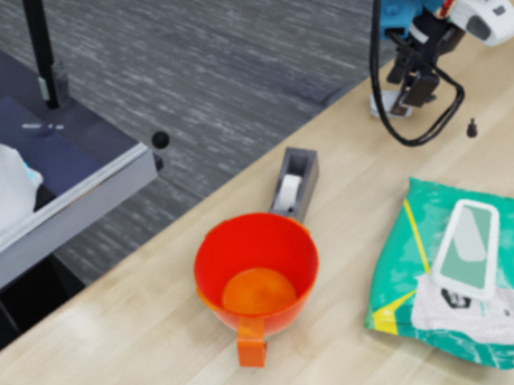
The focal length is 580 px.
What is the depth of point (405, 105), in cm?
83.4
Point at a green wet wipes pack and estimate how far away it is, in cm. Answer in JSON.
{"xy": [468, 257], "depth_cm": 64.8}
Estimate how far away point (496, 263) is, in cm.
64.8
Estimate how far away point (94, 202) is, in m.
0.900
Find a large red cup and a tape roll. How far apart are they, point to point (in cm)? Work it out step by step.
Large red cup: pixel (273, 285), depth ≈ 69.9 cm
Tape roll: pixel (288, 194), depth ≈ 73.1 cm
Gap across the image ≈ 11.0 cm
Depth gap = 73.1 − 69.9 = 3.2 cm
Straight-line distance = √(gap across the image² + depth gap²) = √(11.0² + 3.2²) = 11.5 cm
